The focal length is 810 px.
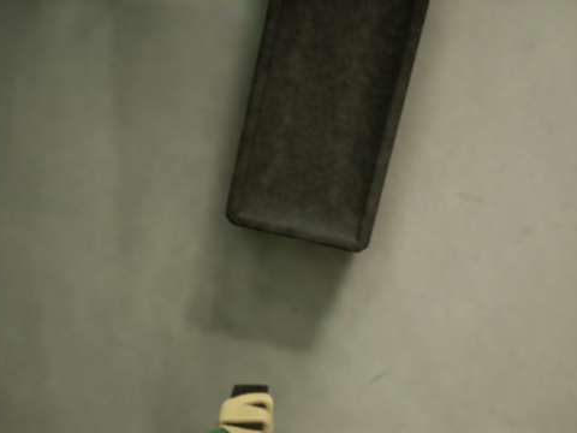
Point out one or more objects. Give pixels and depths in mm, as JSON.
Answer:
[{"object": "dark grey rectangular block", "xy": [319, 194], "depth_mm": 264}]

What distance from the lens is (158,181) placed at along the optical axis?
0.973 feet

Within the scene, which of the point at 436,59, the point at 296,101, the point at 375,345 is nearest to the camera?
the point at 296,101

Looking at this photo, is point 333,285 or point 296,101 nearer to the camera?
point 296,101

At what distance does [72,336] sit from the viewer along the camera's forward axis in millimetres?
310

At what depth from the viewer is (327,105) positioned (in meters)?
0.258

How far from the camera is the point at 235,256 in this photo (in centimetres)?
30.1

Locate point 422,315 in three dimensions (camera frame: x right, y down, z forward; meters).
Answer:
(0.050, 0.037, 0.301)

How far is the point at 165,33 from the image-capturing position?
0.938 ft

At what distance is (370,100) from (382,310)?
85 mm

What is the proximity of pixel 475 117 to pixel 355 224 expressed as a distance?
2.43 inches

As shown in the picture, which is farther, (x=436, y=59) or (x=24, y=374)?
(x=24, y=374)

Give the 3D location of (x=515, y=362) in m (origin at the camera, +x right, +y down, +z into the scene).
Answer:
(0.085, 0.055, 0.303)

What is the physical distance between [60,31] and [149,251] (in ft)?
0.279

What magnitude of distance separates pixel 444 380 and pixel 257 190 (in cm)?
10.7

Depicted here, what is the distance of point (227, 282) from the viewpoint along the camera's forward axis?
0.303 meters

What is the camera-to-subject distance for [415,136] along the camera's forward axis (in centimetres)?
28.8

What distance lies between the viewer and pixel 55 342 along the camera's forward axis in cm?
31.1
